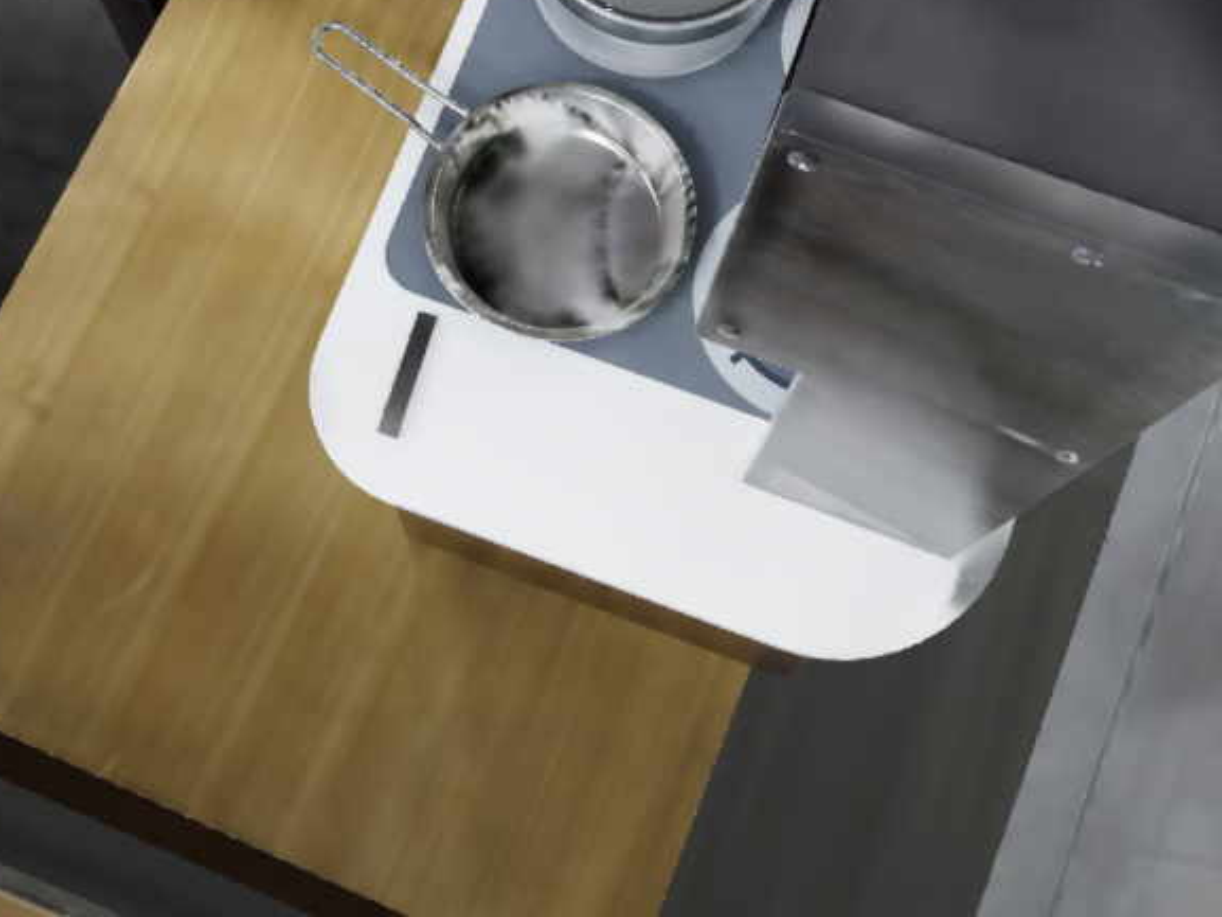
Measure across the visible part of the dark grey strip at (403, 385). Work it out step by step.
Physical size ≈ 5.8 cm
Edge pixels: (386, 435), (428, 313)
Size in the image = √((428 − 386)² + (435 − 313)²) = 129 px
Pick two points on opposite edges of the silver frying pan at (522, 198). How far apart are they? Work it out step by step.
Physical size ≈ 10.4 cm
Edge pixels: (460, 302), (515, 89)
Size in the image = √((515 − 460)² + (302 − 89)²) = 220 px
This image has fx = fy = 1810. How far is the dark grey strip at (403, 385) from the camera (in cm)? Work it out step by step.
Depth = focal length × physical size / size in the image = 1810 × 5.8 / 129 = 81.4 cm
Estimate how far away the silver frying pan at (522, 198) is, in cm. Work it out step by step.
Depth = focal length × physical size / size in the image = 1810 × 10.4 / 220 = 85.6 cm
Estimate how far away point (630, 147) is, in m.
0.836
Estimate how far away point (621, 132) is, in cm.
83.3
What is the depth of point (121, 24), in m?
1.590
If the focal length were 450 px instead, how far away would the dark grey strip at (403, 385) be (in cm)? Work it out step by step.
Depth = focal length × physical size / size in the image = 450 × 5.8 / 129 = 20.2 cm
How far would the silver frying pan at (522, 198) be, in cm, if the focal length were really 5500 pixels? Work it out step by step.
Depth = focal length × physical size / size in the image = 5500 × 10.4 / 220 = 260.0 cm
